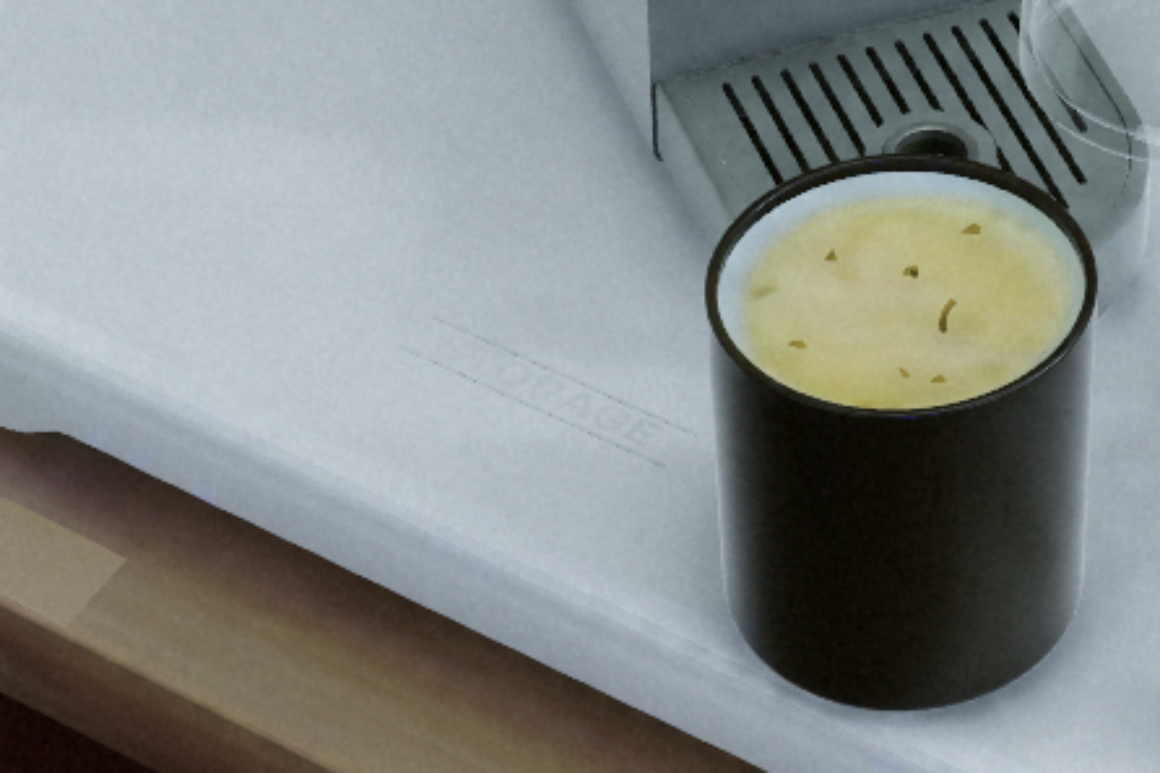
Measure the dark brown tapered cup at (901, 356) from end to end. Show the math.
Real span ≈ 12.8 cm
Opposite edges: (901, 153), (901, 713)
Span in the image = 713 − 153 = 560 px
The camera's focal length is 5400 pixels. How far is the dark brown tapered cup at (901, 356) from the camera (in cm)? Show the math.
Distance = focal length × real span / span in the image = 5400 × 12.8 / 560 = 123.4 cm
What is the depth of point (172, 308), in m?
1.35
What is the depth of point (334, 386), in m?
1.33
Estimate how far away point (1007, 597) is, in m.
1.22
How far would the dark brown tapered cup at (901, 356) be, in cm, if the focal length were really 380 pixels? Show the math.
Distance = focal length × real span / span in the image = 380 × 12.8 / 560 = 8.7 cm
